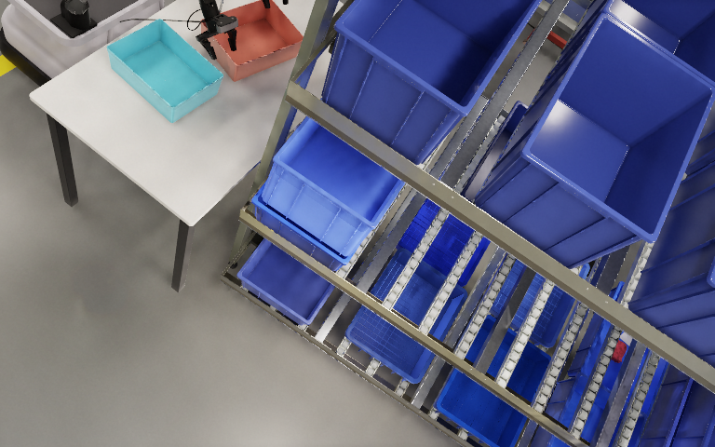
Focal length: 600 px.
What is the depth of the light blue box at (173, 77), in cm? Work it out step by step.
Actual span ≈ 33.6 cm
Endpoints: (127, 35), (202, 103)
Span in pixels = √((202 − 127)² + (103 − 35)²) = 101 px
Depth = focal length × actual span ÷ span in pixels = 600 × 33.6 ÷ 101 = 199.6 cm
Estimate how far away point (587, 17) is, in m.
1.74
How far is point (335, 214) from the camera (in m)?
1.74
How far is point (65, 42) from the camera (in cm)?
212.8
